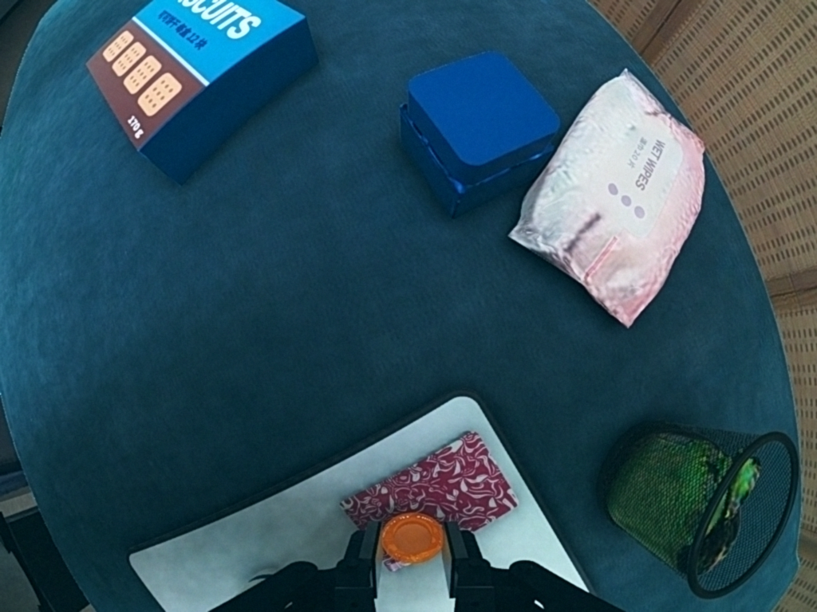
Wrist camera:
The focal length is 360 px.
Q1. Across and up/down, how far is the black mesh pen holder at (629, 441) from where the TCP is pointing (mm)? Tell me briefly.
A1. Shift 138 millimeters to the right and 32 millimeters up.

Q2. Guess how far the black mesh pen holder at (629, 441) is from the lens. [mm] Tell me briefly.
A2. Roughly 189 millimeters.

